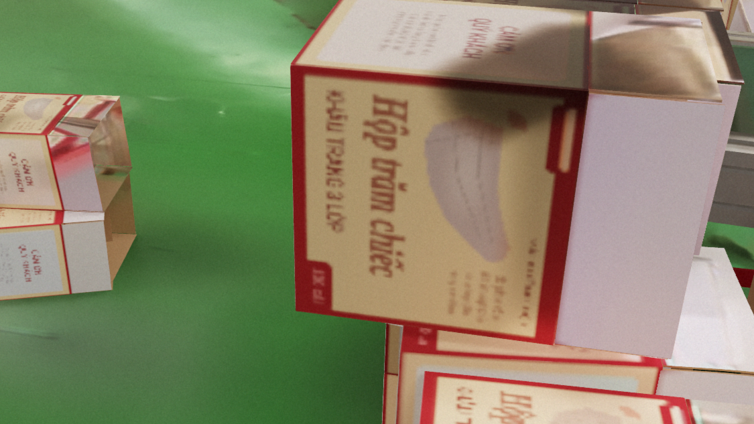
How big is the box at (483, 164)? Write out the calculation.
True span ~ 28.8 cm
Endpoints: (291, 141), (706, 192)
Span in the image = sqrt((706 - 291)**2 + (192 - 141)**2) = 418 px
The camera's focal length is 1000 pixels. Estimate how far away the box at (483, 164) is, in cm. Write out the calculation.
Distance = focal length * true span / span in the image = 1000 * 28.8 / 418 = 68.9 cm
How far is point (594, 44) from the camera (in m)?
0.729
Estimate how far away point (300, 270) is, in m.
0.774
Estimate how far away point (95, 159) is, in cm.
223.6
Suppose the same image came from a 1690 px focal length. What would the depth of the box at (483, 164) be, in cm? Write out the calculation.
Distance = focal length * true span / span in the image = 1690 * 28.8 / 418 = 116.4 cm
